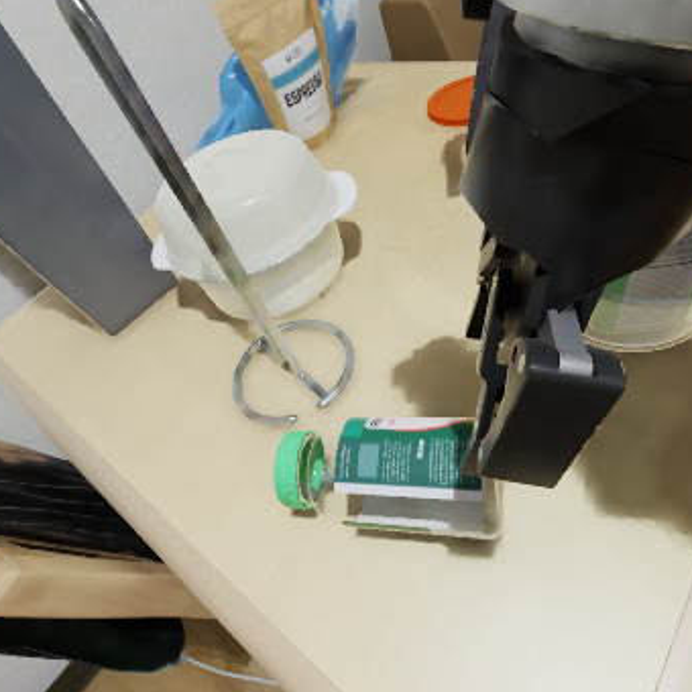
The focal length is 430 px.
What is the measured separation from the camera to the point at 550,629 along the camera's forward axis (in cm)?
24.9

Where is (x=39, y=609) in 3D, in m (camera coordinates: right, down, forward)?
(-0.215, 0.191, 0.297)

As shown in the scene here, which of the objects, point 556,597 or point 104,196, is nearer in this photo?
point 556,597

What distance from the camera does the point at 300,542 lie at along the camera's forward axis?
331mm

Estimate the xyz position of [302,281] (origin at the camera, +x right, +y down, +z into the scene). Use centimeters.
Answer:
(-4.6, -6.1, 49.0)

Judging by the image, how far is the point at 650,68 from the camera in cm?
9.9

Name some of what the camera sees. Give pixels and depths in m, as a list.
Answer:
- jar [383,485]: 0.267 m
- metal paper towel holder [135,102]: 0.260 m
- brown paper pouch [263,21]: 0.670 m

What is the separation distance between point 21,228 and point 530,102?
52.1 cm

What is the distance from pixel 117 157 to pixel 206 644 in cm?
107.5

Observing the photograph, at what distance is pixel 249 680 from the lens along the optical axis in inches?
36.76

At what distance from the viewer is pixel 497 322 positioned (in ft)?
0.534

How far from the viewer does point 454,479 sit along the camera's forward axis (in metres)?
0.254

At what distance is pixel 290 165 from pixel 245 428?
0.258 m

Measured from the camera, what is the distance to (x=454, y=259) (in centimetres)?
49.8

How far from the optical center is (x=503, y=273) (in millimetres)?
162

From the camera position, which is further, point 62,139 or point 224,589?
point 62,139

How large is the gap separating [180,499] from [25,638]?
0.604 feet

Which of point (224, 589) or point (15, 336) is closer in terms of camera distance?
point (224, 589)
